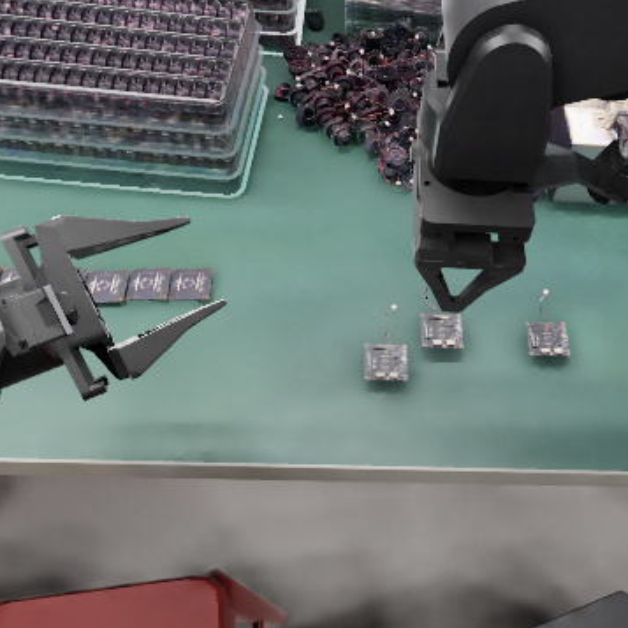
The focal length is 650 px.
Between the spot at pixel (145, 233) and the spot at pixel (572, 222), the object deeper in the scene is the spot at pixel (572, 222).
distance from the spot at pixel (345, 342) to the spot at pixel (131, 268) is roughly 22 cm
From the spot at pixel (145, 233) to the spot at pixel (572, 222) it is 47 cm.
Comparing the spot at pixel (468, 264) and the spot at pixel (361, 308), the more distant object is the spot at pixel (361, 308).
